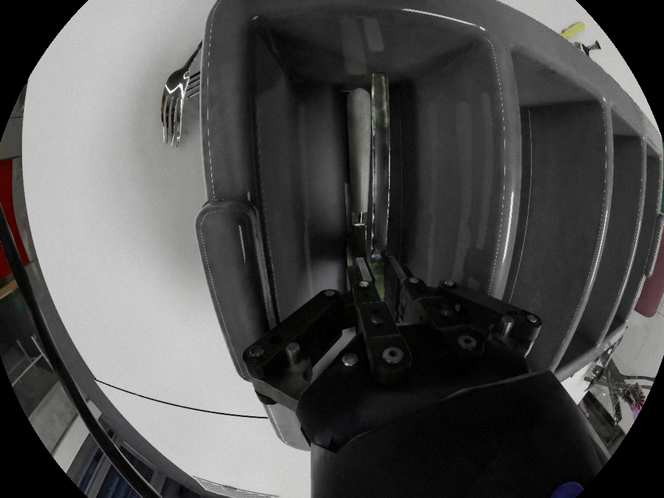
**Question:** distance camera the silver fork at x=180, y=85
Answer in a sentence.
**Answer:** Along the camera's viewing axis, the silver fork at x=180, y=85 is 13.0 cm out.

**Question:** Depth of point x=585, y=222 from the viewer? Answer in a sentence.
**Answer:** Relative to the camera, point x=585, y=222 sits at a depth of 11.3 cm.

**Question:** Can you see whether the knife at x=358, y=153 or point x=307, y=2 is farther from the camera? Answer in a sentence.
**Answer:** For the knife at x=358, y=153 versus point x=307, y=2, the deeper object is the knife at x=358, y=153.

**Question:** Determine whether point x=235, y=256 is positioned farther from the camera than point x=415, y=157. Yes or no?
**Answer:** no

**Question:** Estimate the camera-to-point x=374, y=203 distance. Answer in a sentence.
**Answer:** The range from the camera to point x=374, y=203 is 14.4 cm.

